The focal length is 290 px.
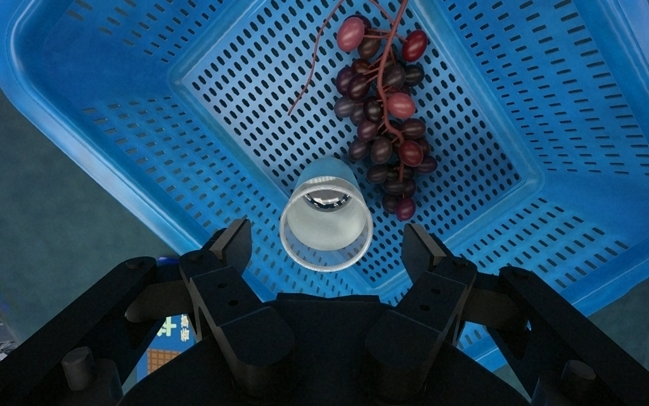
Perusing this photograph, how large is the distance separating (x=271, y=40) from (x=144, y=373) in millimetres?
329

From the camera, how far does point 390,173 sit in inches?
9.44

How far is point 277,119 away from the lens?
24.2cm

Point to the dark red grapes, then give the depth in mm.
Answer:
(350, 32), 182 mm

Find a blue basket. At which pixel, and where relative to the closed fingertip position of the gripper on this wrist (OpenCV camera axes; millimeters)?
[64, 72], offset (-146, -90, 7)

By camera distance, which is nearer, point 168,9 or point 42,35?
point 42,35

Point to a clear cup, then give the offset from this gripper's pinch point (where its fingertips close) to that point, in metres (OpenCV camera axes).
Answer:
[321, 236], offset (-0.003, 0.007, 0.058)

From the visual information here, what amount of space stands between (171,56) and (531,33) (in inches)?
9.42

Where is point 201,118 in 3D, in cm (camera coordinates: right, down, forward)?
(-10.2, -7.0, 23.8)

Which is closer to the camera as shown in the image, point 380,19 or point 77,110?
point 77,110

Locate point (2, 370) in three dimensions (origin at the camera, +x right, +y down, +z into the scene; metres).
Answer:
(-0.065, 0.034, 0.058)

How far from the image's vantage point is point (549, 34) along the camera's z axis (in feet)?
0.52

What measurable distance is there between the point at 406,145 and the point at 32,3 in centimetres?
21.8

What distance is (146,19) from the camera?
0.17m

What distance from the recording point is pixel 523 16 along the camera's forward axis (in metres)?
0.16

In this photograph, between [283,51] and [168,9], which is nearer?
[168,9]

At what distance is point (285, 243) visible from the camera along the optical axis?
0.16 metres

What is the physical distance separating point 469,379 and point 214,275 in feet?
0.23

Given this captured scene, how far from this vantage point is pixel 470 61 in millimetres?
221

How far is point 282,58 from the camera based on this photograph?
22.8 centimetres
